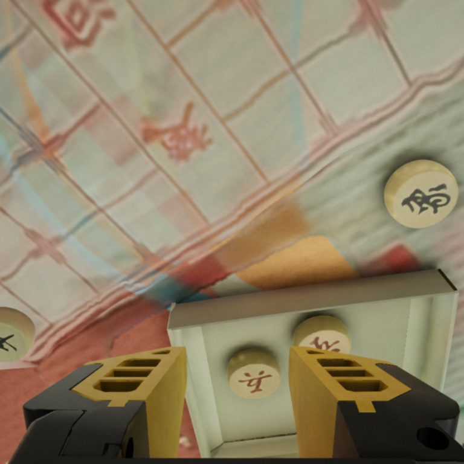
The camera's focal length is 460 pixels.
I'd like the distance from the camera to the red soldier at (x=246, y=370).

About 216 mm

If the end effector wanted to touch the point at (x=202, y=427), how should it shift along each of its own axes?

Left by 18 mm, down by 82 mm, forward by 61 mm

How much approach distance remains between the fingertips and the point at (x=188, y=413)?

About 67 mm

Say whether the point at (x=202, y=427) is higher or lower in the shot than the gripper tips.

Lower

